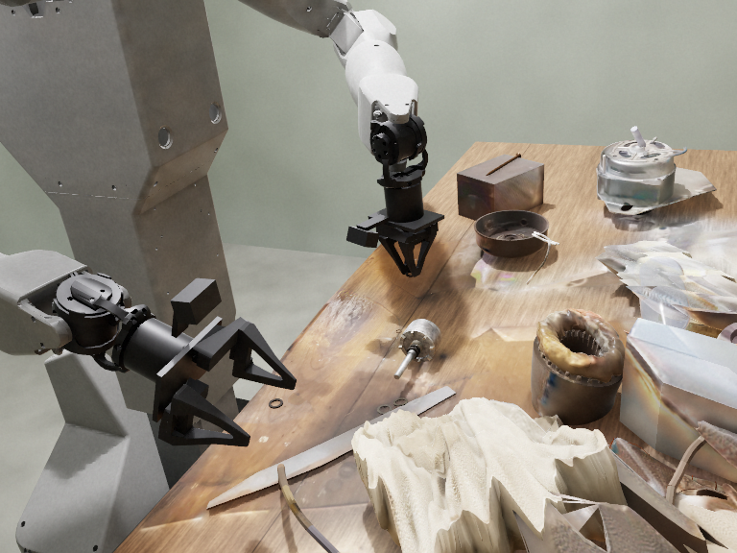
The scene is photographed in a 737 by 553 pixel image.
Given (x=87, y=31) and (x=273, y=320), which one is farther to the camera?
(x=273, y=320)

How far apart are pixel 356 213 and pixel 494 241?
1.779m

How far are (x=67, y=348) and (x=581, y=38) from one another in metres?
2.050

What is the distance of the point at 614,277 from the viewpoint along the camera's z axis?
120.9cm

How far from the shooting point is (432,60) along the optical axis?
258.4cm

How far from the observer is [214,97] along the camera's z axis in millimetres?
1105

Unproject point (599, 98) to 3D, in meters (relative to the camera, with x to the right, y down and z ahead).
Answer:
(0.754, -0.582, 2.412)

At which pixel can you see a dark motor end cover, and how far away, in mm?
(505,242), 1258 mm

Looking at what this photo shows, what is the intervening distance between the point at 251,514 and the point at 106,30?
2.031ft

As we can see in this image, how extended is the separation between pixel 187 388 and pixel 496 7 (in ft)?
6.820

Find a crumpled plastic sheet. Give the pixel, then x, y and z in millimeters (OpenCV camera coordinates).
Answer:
[704,302], at (471, 37, 1033)

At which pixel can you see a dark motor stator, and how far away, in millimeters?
(585, 368), 854 millimeters

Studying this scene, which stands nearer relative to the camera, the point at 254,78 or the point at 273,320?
the point at 273,320

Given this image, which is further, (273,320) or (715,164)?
(273,320)

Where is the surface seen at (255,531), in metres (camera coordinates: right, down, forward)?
(-0.122, 0.276, 0.800)

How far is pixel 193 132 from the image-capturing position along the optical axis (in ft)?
3.506

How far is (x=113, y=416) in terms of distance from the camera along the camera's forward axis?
1.409 m

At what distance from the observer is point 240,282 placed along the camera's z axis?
3016 millimetres

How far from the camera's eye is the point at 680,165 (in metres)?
1.616

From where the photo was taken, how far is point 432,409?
0.954 m
